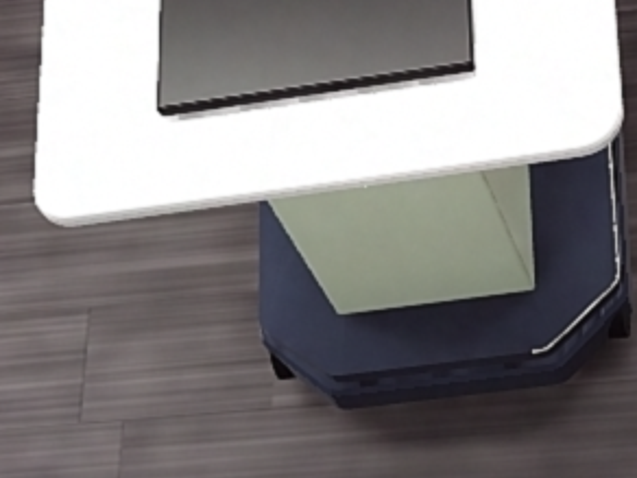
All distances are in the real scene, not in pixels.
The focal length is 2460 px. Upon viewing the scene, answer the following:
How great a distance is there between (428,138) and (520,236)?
52.7 cm

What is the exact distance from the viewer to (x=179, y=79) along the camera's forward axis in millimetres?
2891

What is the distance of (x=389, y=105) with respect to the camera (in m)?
2.819

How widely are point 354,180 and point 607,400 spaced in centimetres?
76.2

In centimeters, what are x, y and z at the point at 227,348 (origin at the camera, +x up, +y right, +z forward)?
(-16.0, -13.2, 360.8)

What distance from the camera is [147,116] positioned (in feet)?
9.526

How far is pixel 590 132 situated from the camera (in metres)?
2.737

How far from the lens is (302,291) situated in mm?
3450

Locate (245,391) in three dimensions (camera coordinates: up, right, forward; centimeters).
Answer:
(-22.1, -10.6, 356.8)

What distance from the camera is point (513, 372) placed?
333.8 cm

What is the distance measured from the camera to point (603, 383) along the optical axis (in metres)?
3.420

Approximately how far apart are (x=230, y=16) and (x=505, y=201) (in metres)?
0.497

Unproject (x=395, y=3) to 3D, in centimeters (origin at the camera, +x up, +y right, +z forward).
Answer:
(27.4, 9.0, 285.7)

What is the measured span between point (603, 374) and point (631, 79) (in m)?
0.475

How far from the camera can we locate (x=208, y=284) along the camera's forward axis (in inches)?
144.32

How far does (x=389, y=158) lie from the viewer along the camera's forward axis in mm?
2791
